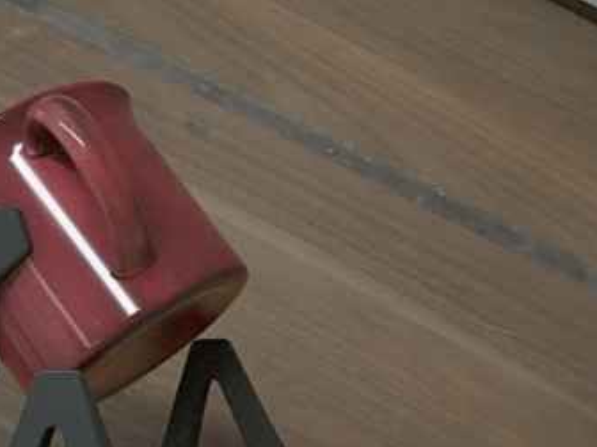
Weighing the point at (521, 304) against the red cup located at (105, 245) for camera distance, the nearer is the red cup located at (105, 245).
From the lens, the point at (31, 252) is about 35.5cm away.
The direct distance between the red cup located at (105, 245) and the point at (66, 162) works out to 3.0cm.
